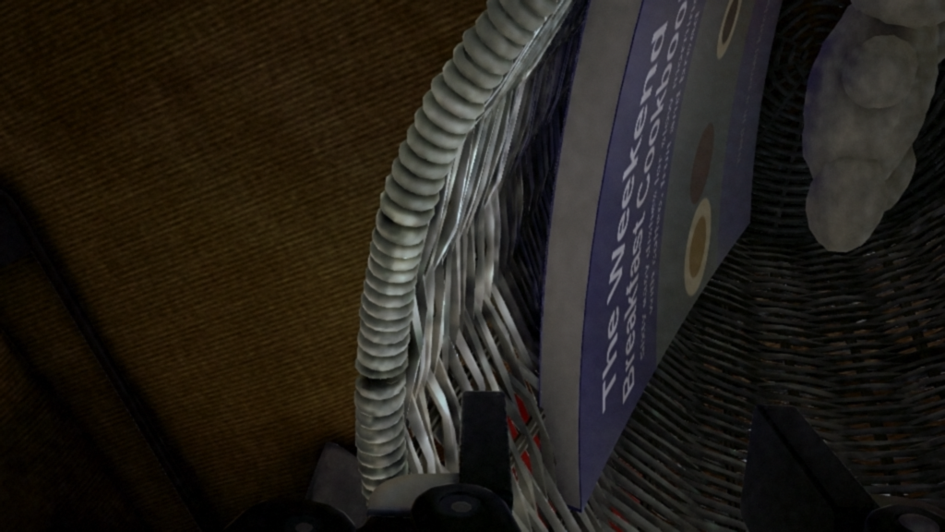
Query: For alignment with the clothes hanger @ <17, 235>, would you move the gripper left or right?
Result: Going by the photo, left.
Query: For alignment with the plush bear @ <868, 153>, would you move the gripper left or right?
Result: Going by the photo, right.
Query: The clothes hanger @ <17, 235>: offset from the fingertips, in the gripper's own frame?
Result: In the end effector's own frame, reaching the clothes hanger @ <17, 235> takes a move of 25.9 cm left, 3.8 cm down and 32.2 cm forward.
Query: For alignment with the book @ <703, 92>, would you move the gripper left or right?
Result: Going by the photo, right.
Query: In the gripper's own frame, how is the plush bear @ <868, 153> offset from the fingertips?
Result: Move the gripper 12.2 cm right, 2.2 cm up and 19.9 cm forward.
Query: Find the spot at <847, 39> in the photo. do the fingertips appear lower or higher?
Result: In the photo, the fingertips appear lower than the spot at <847, 39>.
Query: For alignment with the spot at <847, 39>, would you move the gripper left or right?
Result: Going by the photo, right.
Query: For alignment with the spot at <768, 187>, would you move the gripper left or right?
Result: Going by the photo, right.
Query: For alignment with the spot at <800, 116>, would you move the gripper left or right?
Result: Going by the photo, right.
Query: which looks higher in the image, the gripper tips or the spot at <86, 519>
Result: In the image, the gripper tips appear higher than the spot at <86, 519>.
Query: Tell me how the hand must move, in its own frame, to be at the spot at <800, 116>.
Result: In the gripper's own frame, the offset from the fingertips to the spot at <800, 116> is 11.9 cm right, 2.9 cm up and 26.8 cm forward.
